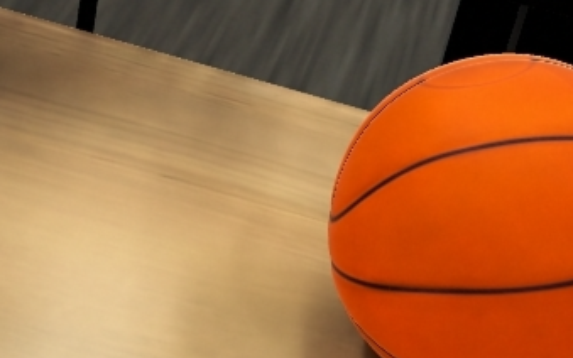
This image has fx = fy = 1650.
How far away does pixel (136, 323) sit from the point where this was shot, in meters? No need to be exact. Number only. 0.42
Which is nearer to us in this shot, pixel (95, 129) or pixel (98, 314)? pixel (98, 314)
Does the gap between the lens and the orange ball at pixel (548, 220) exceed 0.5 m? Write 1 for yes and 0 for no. 0
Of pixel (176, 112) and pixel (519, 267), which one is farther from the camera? pixel (176, 112)
